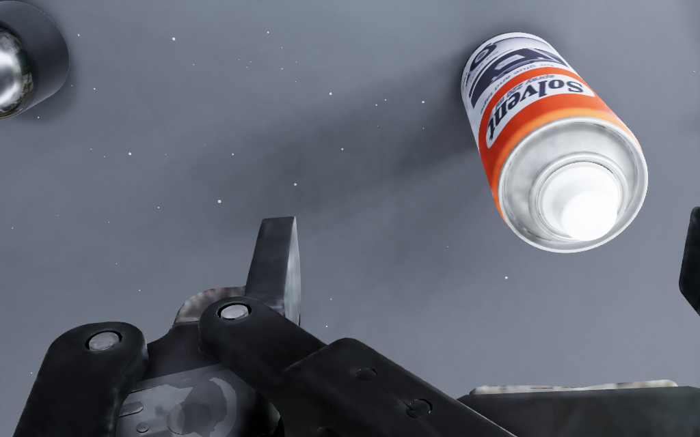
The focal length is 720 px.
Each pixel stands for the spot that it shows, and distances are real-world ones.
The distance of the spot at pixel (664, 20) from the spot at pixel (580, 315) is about 17.4 cm.
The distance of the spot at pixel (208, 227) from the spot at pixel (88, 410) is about 33.2 cm.
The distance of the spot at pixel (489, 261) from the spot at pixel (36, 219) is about 26.7 cm.
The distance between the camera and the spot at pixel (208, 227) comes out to 42.2 cm.
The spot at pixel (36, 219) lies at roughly 42.6 cm from the camera.
